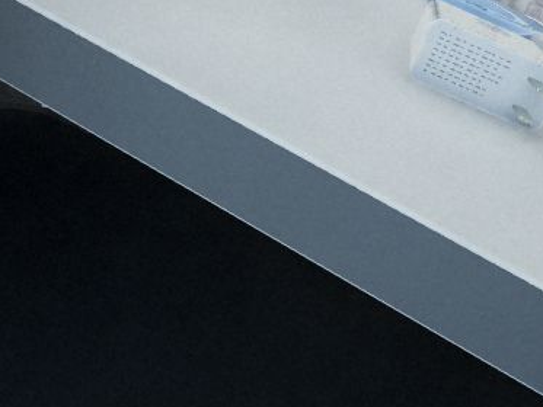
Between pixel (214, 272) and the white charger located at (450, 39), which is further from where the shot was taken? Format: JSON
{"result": "pixel (214, 272)"}

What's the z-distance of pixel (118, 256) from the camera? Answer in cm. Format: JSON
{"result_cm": 32.4}

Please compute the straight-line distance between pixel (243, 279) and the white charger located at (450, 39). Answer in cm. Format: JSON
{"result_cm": 20.1}

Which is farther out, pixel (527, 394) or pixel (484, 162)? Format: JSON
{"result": "pixel (527, 394)"}

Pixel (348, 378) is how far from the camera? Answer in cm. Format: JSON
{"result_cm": 30.0}

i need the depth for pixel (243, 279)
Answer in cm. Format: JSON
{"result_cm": 33.7}

